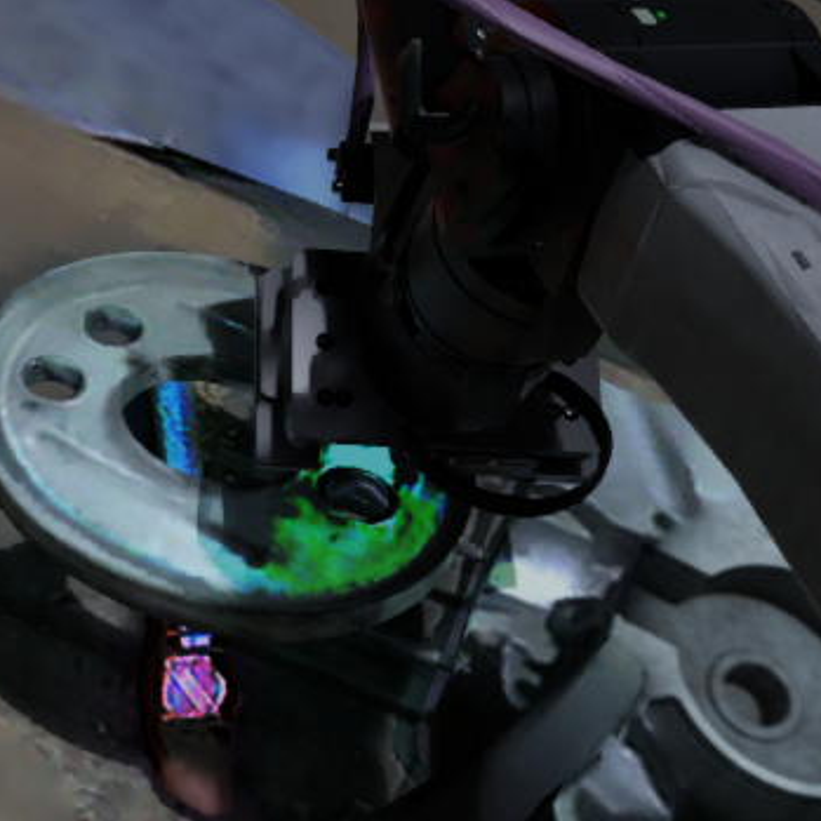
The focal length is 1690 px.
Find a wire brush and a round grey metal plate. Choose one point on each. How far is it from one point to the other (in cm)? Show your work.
Wire brush: at (198, 765), depth ~ 66.1 cm
Round grey metal plate: at (184, 523), depth ~ 58.7 cm
Offset in the image plane ~ 10.1 cm
Depth offset = 66.1 - 58.7 = 7.4 cm
Distance = sqrt(offset in the image plane**2 + depth offset**2) = sqrt(10.1**2 + 7.4**2) = 12.5 cm
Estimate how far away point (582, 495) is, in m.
0.495
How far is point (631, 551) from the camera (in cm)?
65.3
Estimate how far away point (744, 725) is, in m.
0.620
